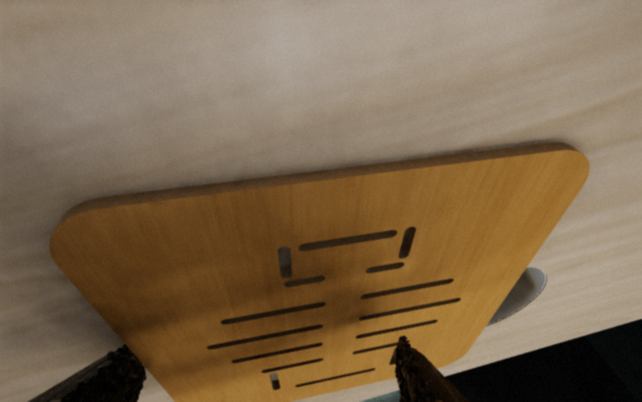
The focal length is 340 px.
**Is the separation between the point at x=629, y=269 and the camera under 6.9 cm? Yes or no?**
No

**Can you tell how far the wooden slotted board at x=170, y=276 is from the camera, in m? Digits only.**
0.088

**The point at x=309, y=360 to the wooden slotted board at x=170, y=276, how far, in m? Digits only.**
0.082

